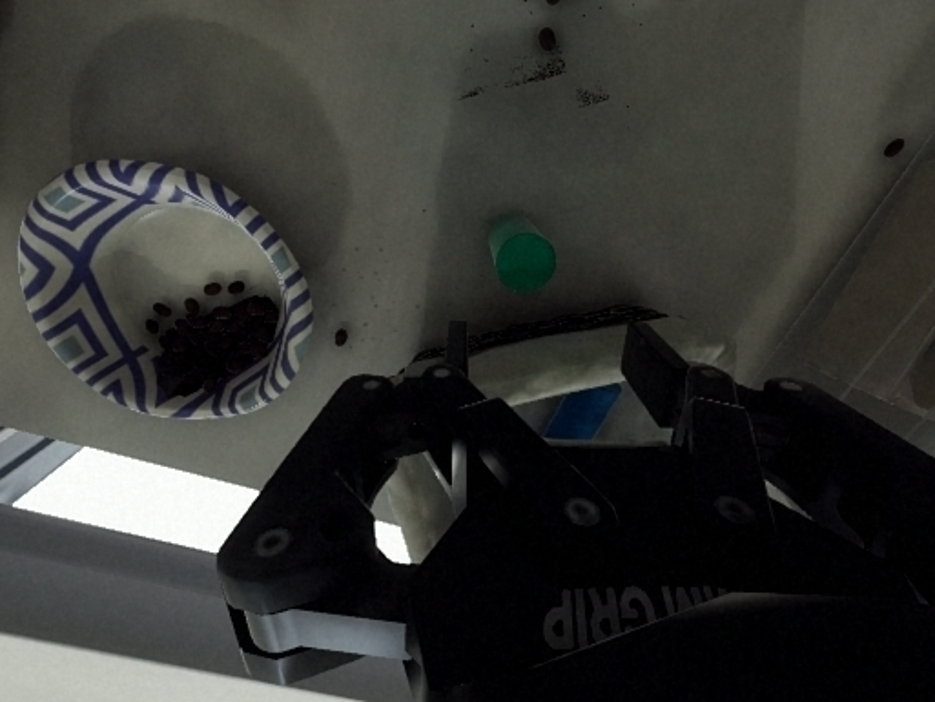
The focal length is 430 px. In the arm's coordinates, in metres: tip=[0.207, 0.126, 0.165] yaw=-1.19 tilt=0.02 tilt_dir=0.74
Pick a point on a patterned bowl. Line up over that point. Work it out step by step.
Patterned bowl: at (99, 307)
Where the gripper would land: (513, 270)
Gap right in the image ≈ -0.245 m
Gap up in the image ≈ -0.021 m
Image right, in the arm's axes = (cos(yaw), sin(yaw)) = (cos(-1.19), sin(-1.19)) = (0.372, -0.928)
Image up, in the arm's axes = (-sin(yaw), cos(yaw)) = (0.928, 0.372)
Move = gap right × image right + gap up × image up = -0.245 × (0.372, -0.928) + (-0.021) × (0.928, 0.372) = (-0.111, 0.220) m
New position = tip + move = (0.207, 0.126) + (-0.111, 0.220) = (0.096, 0.346) m
Distance to move = √((-0.111)² + 0.220²) = 0.246 m
Lined up to begin with (within 0.02 m)? 0.246 ≥ 0.02, so no
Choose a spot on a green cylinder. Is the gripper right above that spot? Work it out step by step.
Green cylinder: at (529, 248)
Where the gripper would land: (513, 270)
Gap right in the image ≈ -0.001 m
Gap up in the image ≈ 0.026 m
Image right, in the arm's axes = (cos(yaw), sin(yaw)) = (cos(-1.19), sin(-1.19)) = (0.372, -0.928)
Image up, in the arm's axes = (-sin(yaw), cos(yaw)) = (0.928, 0.372)
Move = gap right × image right + gap up × image up = -0.001 × (0.372, -0.928) + 0.026 × (0.928, 0.372) = (0.024, 0.011) m
New position = tip + move = (0.207, 0.126) + (0.024, 0.011) = (0.231, 0.137) m
Distance to move = √(0.024² + 0.011²) = 0.026 m
Lined up (within 0.02 m)? 0.026 ≥ 0.02, so no
